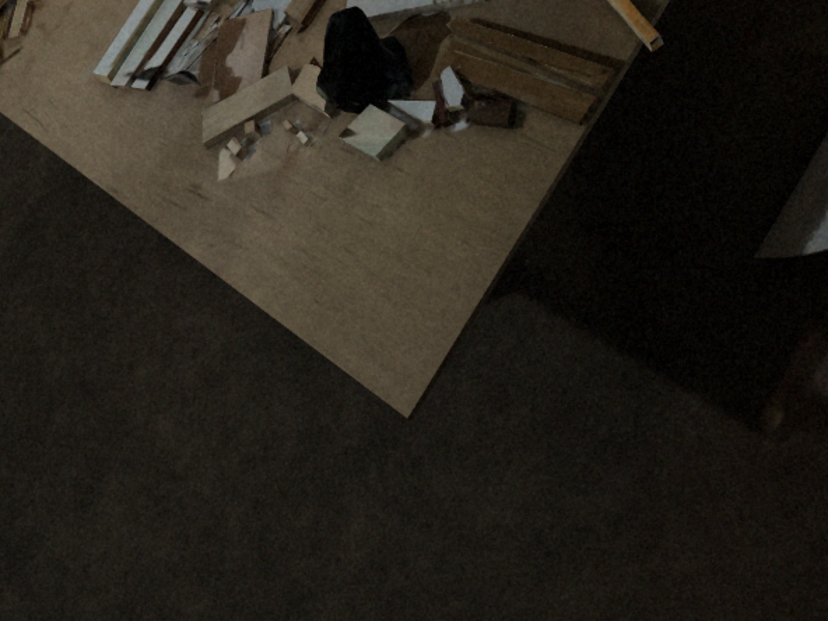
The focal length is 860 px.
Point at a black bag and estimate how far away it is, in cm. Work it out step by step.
Position in the image: (346, 53)
Edge pixels: (323, 54), (411, 69)
Size in pixels = sqrt((411 - 323)^2 + (69 - 54)^2) = 89 px
Real size ≈ 17.1 cm
Depth = focal length * real size / size in pixels = 860 * 17.1 / 89 = 165.2 cm
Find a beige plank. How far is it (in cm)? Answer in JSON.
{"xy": [259, 97], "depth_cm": 182.4}
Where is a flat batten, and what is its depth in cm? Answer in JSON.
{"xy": [560, 97], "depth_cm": 153.1}
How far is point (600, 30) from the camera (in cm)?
156.0
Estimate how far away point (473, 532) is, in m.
2.097
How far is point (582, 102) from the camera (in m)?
1.508
